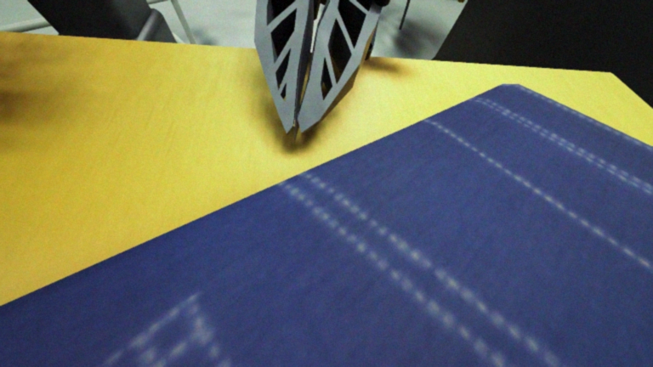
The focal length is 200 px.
Input: depth of the point at column 320, row 333
a: 6 centimeters b: 1 centimeter c: 4 centimeters d: 2 centimeters
Output: c: 4 centimeters
Input: Looking at this photo, what's the depth of the point at column 275, row 72?
a: 9 centimeters b: 4 centimeters c: 6 centimeters d: 3 centimeters
Output: a: 9 centimeters
Input: hey which is further back, the point at column 123, row 16 or the point at column 568, row 7
a: the point at column 568, row 7 b: the point at column 123, row 16
Output: a: the point at column 568, row 7
Input: Give the depth of the point at column 463, row 155 relative to the camera.
a: 3 centimeters b: 7 centimeters c: 2 centimeters d: 14 centimeters
Output: b: 7 centimeters
Input: What is the distance between the camera and the point at column 88, row 246?
a: 14 centimeters b: 8 centimeters c: 27 centimeters d: 4 centimeters
Output: b: 8 centimeters
Input: How far into the scene is the point at column 46, row 281, counting from the camera?
a: 7 centimeters b: 4 centimeters
Output: a: 7 centimeters
